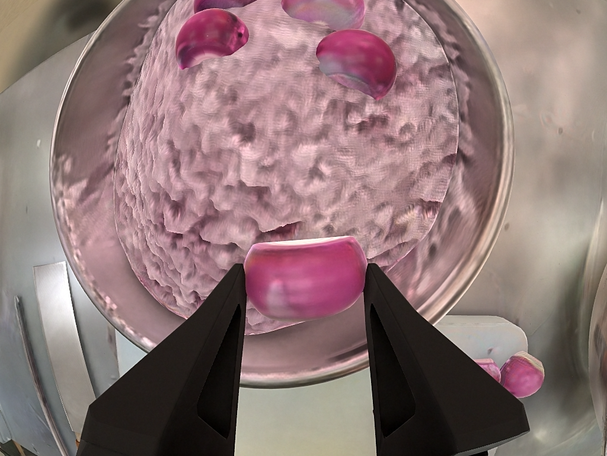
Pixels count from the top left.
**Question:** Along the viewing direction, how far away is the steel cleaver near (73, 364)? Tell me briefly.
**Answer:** About 290 millimetres.

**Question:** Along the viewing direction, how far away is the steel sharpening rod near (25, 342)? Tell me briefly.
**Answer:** About 304 millimetres.

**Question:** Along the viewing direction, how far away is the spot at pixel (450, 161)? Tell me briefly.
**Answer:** About 180 millimetres.

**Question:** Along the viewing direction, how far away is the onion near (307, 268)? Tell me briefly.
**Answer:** About 103 millimetres.

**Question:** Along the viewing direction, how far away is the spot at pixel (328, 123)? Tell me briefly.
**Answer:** About 145 millimetres.

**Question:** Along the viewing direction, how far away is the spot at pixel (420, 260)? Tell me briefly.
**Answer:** About 181 millimetres.

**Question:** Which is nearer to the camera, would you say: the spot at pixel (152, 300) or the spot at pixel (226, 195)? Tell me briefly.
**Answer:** The spot at pixel (226, 195) is the nearer one.

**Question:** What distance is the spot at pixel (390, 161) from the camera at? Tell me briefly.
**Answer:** The spot at pixel (390, 161) sits about 160 millimetres away.

